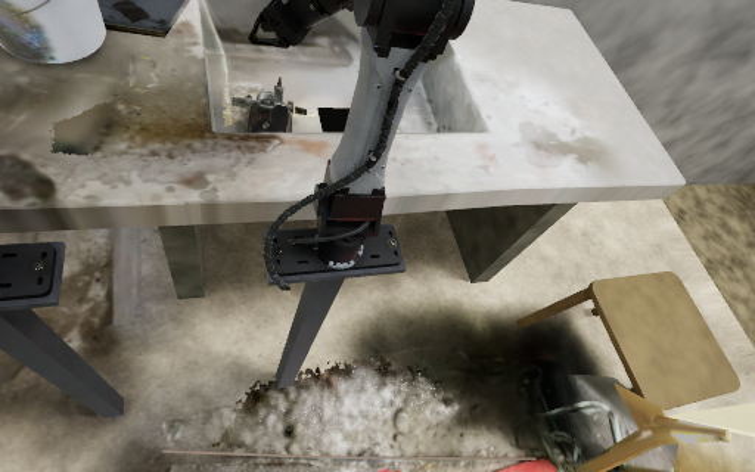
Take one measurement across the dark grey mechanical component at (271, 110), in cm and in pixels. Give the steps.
Actual size ~ 11.5 cm
Edges: (243, 123), (292, 101)
Size in the image = sqrt((292 - 243)**2 + (123 - 101)**2) = 54 px
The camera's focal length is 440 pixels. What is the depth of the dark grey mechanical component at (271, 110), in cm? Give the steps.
Depth = focal length * actual size / size in the image = 440 * 11.5 / 54 = 93.7 cm
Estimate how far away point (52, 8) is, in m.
0.634
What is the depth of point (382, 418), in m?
1.412
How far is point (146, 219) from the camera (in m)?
0.660
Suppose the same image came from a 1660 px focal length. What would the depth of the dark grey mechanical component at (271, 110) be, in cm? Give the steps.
Depth = focal length * actual size / size in the image = 1660 * 11.5 / 54 = 353.5 cm
